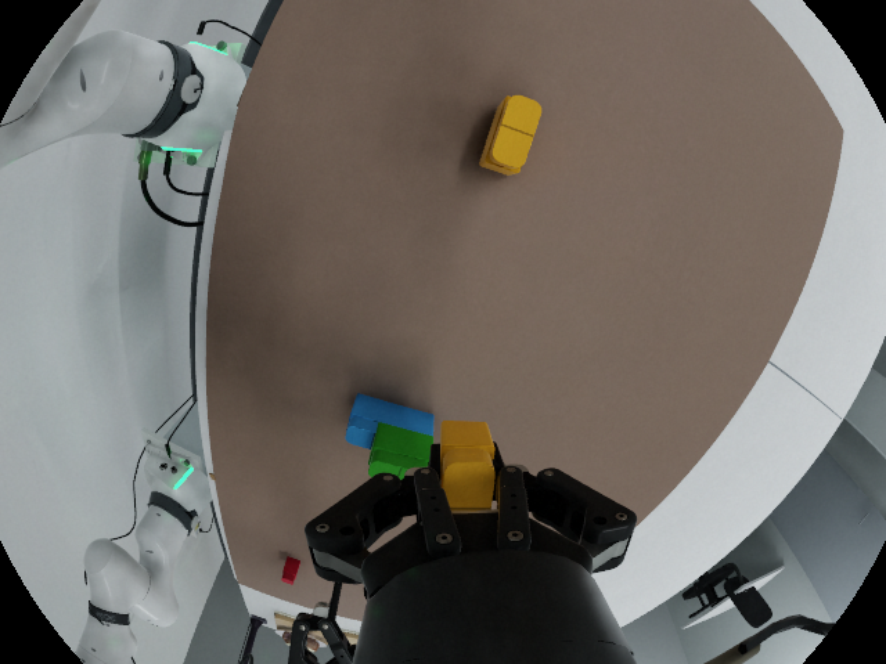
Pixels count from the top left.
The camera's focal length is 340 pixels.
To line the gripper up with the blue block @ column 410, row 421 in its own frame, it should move 1.9 inches left and 1.4 inches down.
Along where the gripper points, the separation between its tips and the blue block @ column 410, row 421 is 6.1 inches.
